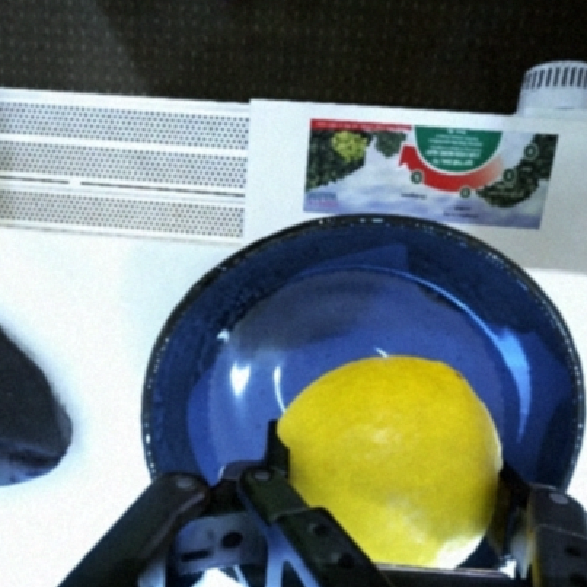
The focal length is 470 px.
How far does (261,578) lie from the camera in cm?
10.6

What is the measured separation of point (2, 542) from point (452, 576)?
323 mm

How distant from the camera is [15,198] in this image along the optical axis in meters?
0.426

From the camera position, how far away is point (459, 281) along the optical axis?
0.212 metres

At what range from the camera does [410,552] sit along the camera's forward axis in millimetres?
118

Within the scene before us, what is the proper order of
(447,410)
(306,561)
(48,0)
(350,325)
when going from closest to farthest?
(306,561)
(447,410)
(350,325)
(48,0)

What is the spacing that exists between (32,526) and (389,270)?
0.277m

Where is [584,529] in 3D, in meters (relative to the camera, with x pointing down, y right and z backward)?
(0.052, 0.064, -0.100)

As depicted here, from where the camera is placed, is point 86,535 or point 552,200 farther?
point 552,200

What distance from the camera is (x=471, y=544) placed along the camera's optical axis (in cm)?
12.4

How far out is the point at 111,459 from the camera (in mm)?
276

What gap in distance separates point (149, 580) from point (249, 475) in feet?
0.114

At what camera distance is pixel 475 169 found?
0.402 metres

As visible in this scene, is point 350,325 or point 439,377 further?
point 350,325

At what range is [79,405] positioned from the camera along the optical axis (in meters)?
0.272

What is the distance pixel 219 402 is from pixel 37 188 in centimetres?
30.5

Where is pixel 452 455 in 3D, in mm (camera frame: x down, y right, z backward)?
(43, 42, -120)

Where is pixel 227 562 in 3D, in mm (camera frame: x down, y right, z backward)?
(65, -16, -106)

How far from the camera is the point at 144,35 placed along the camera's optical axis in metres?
0.980

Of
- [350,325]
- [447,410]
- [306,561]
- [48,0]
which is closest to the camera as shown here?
[306,561]

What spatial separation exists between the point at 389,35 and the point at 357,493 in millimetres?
1018

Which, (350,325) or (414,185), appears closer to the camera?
(350,325)

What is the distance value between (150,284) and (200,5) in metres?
0.908
